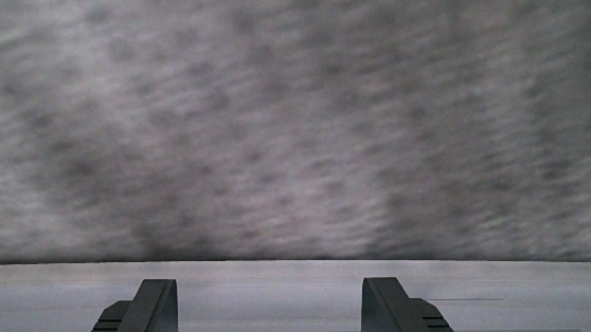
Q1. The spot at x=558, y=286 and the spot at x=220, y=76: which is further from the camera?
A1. My answer is the spot at x=558, y=286.

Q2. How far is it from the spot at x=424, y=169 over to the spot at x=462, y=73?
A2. That's roughly 2.5 cm.

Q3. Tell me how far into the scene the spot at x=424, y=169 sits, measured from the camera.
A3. I'd say 14.5 cm.

